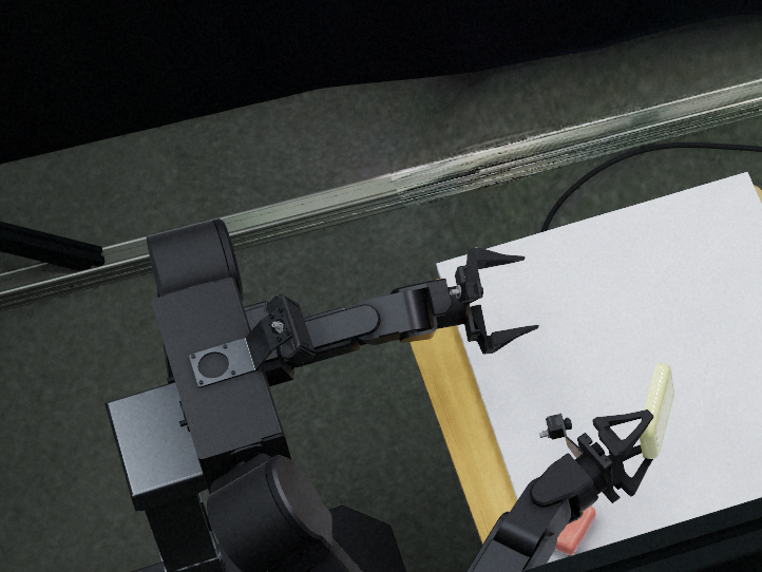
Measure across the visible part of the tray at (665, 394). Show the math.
True size: about 13.0 cm
Edges: (645, 457), (668, 365)
Apparent size = sqrt((668 - 645)^2 + (457 - 365)^2) = 95 px
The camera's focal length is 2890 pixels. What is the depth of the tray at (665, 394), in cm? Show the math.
Distance = focal length * true size / apparent size = 2890 * 13.0 / 95 = 395.5 cm
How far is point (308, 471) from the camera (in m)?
4.980
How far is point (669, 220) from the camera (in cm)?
443.2
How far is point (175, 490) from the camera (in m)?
3.754
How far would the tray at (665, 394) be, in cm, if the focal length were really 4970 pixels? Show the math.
Distance = focal length * true size / apparent size = 4970 * 13.0 / 95 = 680.1 cm
